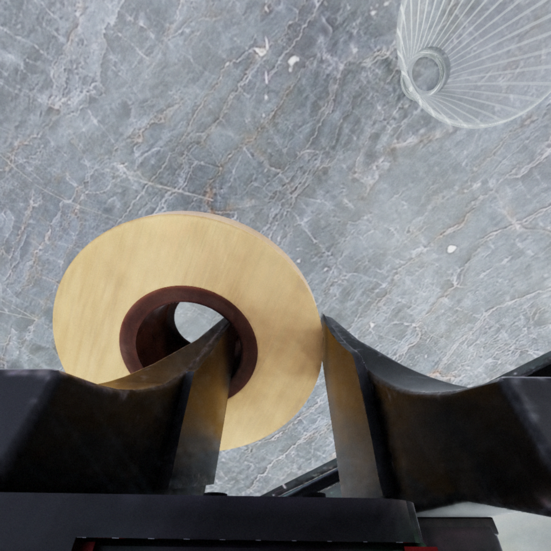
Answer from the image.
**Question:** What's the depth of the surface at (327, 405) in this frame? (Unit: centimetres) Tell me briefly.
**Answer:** I'd estimate 31.7 cm.

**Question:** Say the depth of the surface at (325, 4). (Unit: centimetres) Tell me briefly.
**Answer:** Estimated at 21.3 cm.

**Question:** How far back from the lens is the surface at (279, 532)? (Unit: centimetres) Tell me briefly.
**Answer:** 2.4 cm from the camera.

